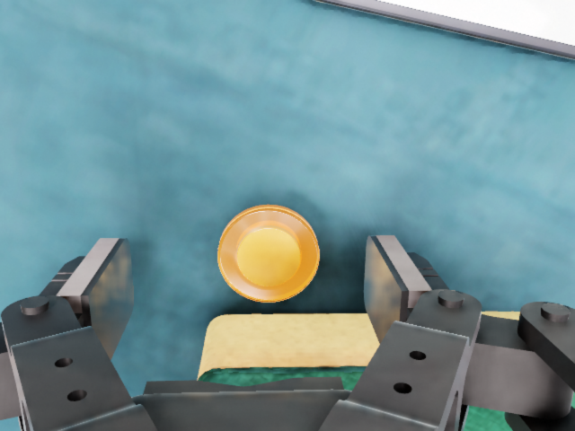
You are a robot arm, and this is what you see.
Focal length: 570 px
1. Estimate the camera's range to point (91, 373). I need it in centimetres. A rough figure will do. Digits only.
8
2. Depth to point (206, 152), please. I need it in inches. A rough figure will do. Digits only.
6
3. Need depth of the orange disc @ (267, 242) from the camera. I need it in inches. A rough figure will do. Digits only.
6
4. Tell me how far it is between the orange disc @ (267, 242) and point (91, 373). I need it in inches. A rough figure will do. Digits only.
3
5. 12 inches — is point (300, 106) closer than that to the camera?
yes
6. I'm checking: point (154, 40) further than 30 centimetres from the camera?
no
